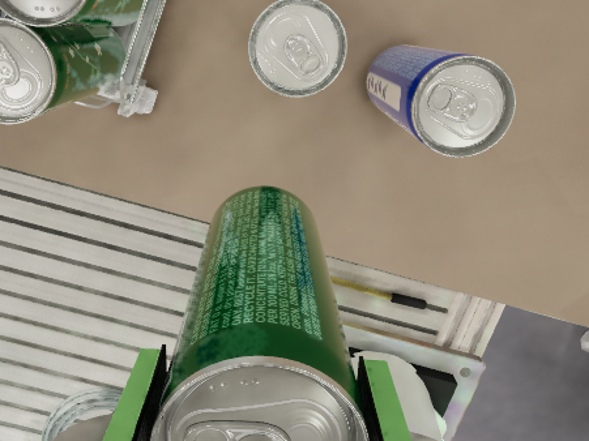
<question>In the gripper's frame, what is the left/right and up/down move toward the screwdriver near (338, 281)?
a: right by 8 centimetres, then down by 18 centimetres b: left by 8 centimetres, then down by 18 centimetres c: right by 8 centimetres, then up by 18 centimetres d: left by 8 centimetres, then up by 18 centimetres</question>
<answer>a: right by 8 centimetres, then down by 18 centimetres</answer>
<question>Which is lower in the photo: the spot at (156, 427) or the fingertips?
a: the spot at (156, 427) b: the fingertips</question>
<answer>a: the spot at (156, 427)</answer>
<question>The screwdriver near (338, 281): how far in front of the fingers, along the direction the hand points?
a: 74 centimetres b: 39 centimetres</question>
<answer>b: 39 centimetres</answer>
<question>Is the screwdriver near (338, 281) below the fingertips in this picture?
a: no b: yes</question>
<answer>a: no</answer>
